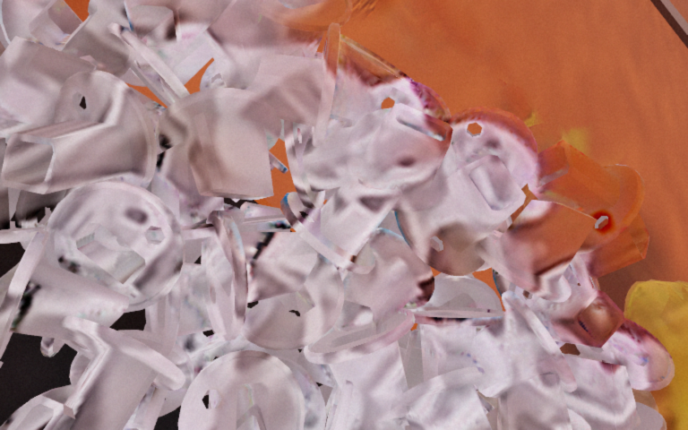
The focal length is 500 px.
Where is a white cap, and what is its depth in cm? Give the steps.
Location: (82, 256)
Opposite edges: (59, 202), (178, 278)
Apparent size = sqrt((178 - 59)^2 + (278 - 202)^2) = 141 px
Physical size ≈ 3.3 cm
Depth = focal length * physical size / apparent size = 500 * 3.3 / 141 = 11.7 cm
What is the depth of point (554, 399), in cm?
14.4
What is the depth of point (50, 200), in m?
0.129
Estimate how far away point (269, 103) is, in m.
0.131
